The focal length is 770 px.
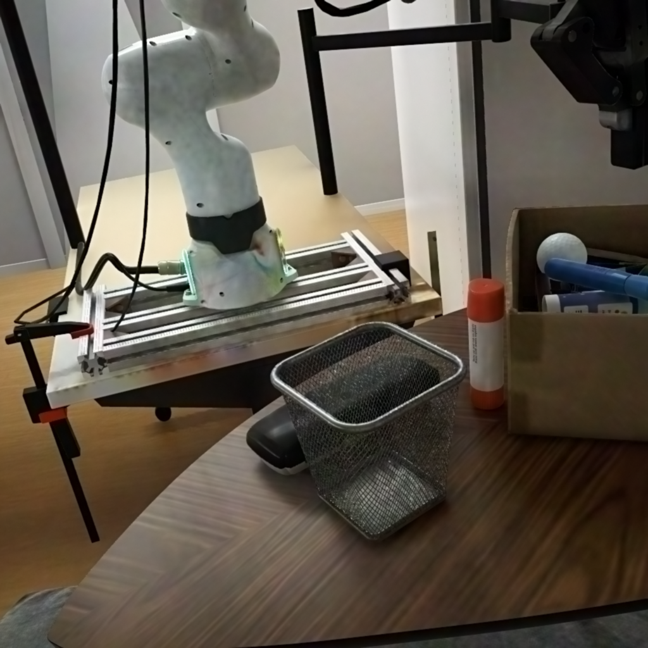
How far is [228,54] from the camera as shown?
3.297 feet

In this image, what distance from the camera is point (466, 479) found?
54.2cm

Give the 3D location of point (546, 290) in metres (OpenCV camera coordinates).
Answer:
(0.187, -0.028, 0.644)

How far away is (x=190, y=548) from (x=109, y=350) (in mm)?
650

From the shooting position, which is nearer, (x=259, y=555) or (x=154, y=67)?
(x=259, y=555)

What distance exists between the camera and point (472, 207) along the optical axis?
198.2 centimetres

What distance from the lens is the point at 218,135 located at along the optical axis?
1.085 m

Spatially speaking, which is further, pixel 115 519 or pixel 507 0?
pixel 115 519

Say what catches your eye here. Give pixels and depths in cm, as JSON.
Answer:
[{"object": "mesh bin", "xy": [369, 486], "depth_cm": 54.2}]

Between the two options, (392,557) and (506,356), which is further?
(506,356)

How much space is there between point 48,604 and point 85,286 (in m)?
0.525

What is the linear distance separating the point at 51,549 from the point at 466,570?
1.721 m

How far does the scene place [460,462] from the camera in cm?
55.9

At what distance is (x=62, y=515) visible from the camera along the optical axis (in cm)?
206.7

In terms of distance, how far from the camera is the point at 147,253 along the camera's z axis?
158.1 cm

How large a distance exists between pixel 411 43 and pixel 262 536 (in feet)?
4.028

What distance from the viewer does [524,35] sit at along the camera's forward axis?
5.955ft

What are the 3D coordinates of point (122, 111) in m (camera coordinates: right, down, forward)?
(-0.265, -0.279, 1.007)
